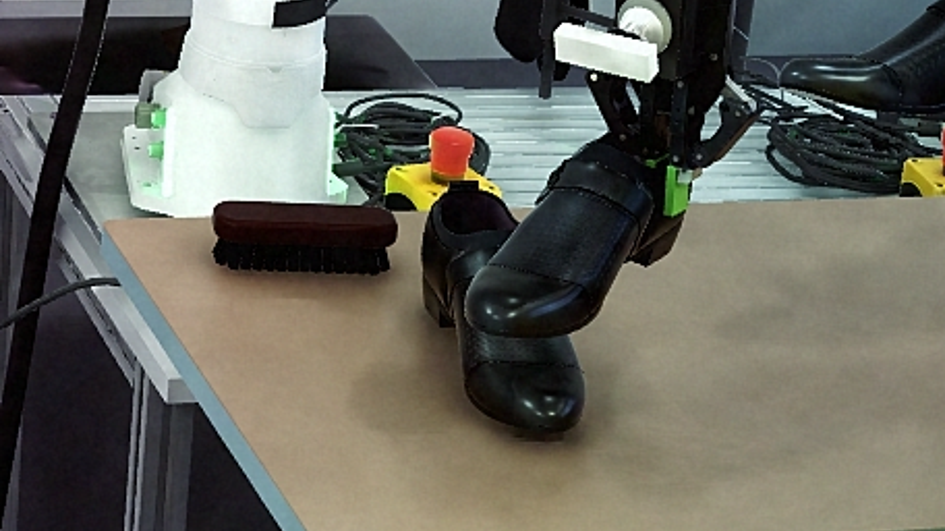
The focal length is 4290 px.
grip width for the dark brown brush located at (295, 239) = 0.05 m
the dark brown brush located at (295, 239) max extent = 0.14 m
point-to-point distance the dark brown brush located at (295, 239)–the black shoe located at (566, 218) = 0.35 m
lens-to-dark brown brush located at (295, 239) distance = 3.24 m
